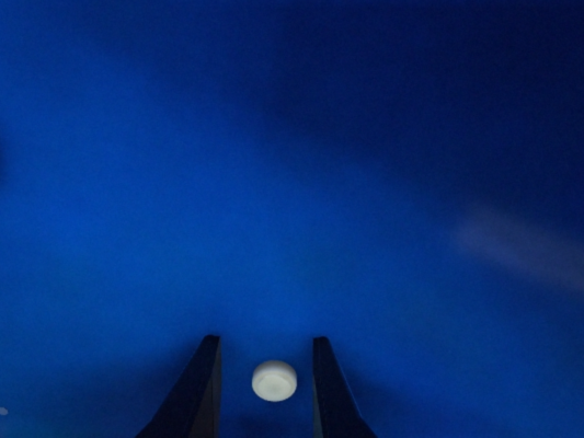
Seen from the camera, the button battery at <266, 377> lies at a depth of 117mm.
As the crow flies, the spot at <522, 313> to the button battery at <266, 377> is 52mm.
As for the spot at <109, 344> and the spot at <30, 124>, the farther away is the spot at <109, 344>.
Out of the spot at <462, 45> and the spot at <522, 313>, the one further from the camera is the spot at <522, 313>.
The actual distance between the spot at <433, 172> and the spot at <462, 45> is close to 21mm.
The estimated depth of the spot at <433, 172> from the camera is 98mm.
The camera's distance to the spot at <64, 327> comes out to 116mm.
